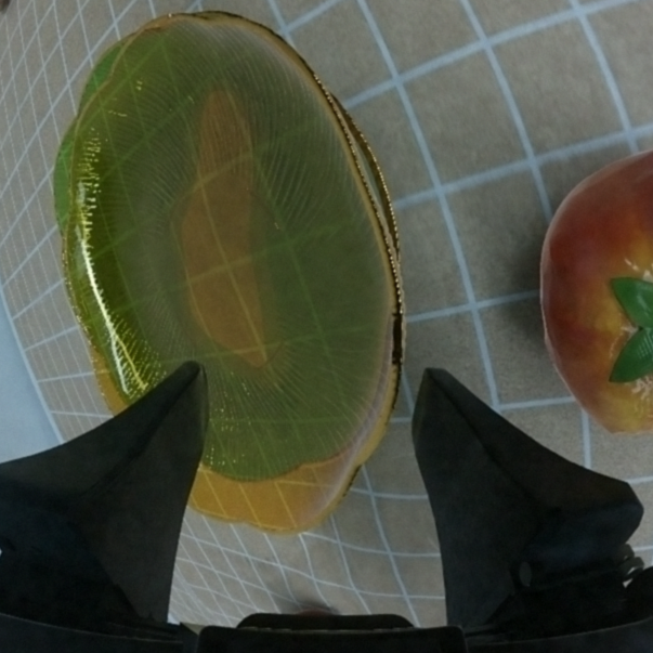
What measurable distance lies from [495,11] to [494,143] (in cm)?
5.2

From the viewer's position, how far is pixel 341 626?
37 millimetres

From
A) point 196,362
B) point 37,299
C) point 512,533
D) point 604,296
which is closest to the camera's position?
point 512,533

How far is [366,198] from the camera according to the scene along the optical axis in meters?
0.11

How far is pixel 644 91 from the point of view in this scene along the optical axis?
0.10m

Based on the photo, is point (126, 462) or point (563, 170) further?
point (563, 170)

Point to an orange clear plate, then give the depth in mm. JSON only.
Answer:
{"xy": [184, 165], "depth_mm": 202}

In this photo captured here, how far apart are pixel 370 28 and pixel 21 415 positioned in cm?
64.3

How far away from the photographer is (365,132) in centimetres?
16.1

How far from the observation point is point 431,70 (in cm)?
13.8

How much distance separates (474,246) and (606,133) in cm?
6.8

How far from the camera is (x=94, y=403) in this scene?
0.39 metres

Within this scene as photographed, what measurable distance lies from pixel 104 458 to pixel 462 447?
0.07m

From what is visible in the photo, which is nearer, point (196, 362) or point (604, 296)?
point (604, 296)

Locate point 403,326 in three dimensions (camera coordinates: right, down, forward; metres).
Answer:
(0.020, 0.000, 0.109)

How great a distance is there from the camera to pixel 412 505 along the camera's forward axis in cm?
21.1

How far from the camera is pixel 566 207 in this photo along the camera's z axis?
9.6cm

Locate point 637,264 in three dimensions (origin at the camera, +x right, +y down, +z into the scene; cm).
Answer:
(7.1, -1.3, 7.8)
